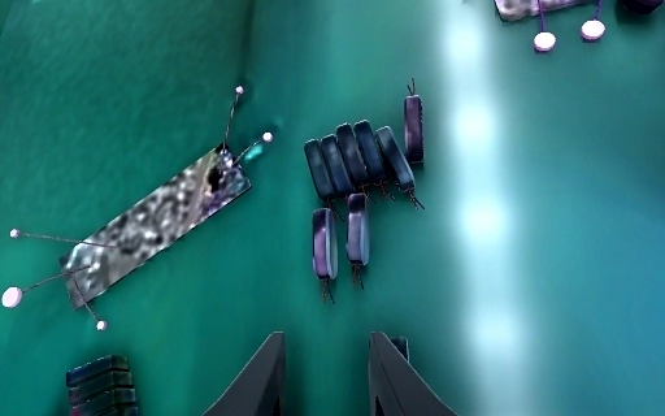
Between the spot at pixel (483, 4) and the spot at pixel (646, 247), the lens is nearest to the spot at pixel (646, 247).
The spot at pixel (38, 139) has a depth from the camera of 18.3 centimetres.
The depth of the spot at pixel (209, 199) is 14.6 centimetres.
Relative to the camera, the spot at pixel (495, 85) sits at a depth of 13.6 centimetres.
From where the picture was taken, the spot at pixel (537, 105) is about 13.0 centimetres away.
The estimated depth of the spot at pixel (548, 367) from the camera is 10.6 centimetres.
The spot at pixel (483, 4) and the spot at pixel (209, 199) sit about 11.8 centimetres from each other.
